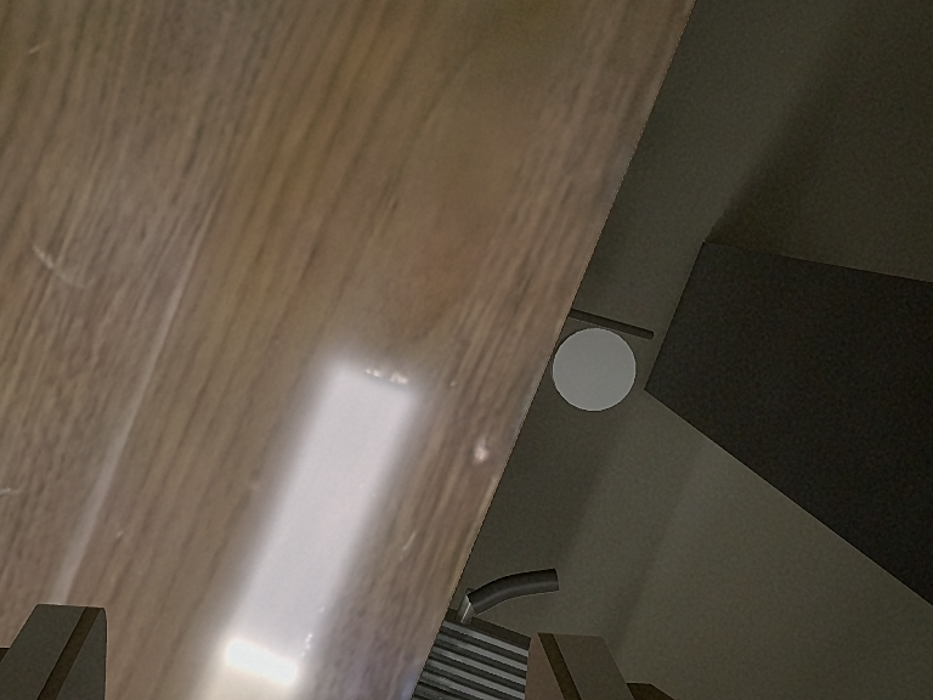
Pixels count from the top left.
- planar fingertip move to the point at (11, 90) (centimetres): 9.3 left, 6.4 up
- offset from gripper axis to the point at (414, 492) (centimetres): 2.6 right, 5.5 down
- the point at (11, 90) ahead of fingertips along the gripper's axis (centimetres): 29.4
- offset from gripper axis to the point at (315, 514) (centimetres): 0.4 left, 6.2 down
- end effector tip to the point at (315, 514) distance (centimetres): 29.1
